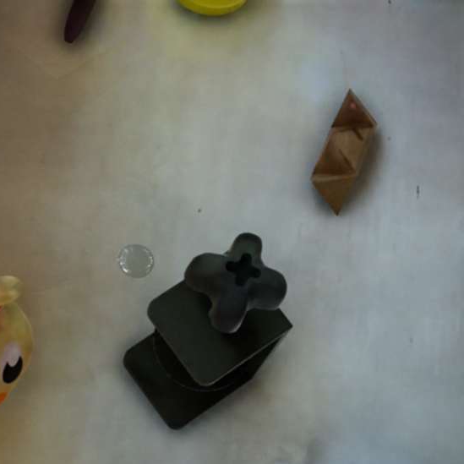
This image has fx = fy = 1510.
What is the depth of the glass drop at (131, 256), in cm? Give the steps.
Real size ≈ 1.9 cm
Endpoints: (122, 247), (148, 273)
Size in the image = √((148 - 122)² + (273 - 247)²) = 37 px
Distance from the camera = focal length · real size / size in the image = 1510 · 1.9 / 37 = 77.5 cm
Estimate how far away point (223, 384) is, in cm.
70.4
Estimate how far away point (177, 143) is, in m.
0.800
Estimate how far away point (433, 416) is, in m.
0.759
